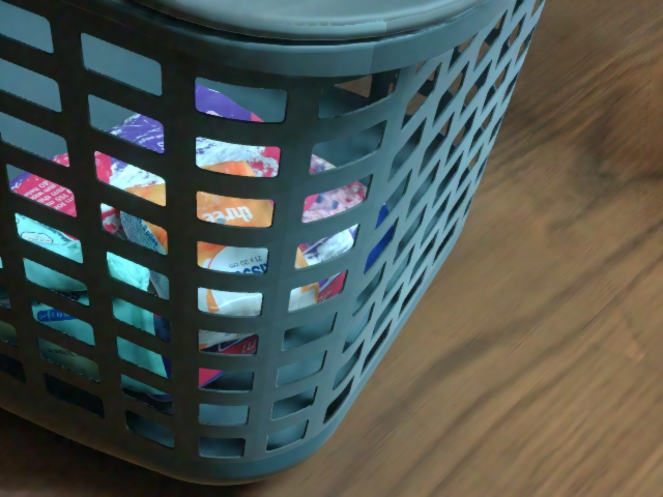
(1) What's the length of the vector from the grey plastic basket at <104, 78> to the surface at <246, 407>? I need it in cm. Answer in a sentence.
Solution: Going straight from the grey plastic basket at <104, 78> to the surface at <246, 407> covers 21 centimetres.
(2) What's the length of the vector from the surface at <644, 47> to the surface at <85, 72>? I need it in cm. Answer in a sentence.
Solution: Going straight from the surface at <644, 47> to the surface at <85, 72> covers 50 centimetres.
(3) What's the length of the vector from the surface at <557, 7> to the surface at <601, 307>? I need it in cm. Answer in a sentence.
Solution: Going straight from the surface at <557, 7> to the surface at <601, 307> covers 25 centimetres.
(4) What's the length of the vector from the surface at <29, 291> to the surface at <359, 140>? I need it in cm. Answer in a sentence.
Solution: Going straight from the surface at <29, 291> to the surface at <359, 140> covers 24 centimetres.
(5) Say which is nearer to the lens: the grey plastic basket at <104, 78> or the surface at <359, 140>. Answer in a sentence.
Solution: From the camera's viewpoint, the closer of the grey plastic basket at <104, 78> and the surface at <359, 140> is the grey plastic basket at <104, 78>.
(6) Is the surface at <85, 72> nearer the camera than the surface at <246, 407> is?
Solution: Yes.
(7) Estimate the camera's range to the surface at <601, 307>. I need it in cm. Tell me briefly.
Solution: The scene depth at the surface at <601, 307> is 66 centimetres.
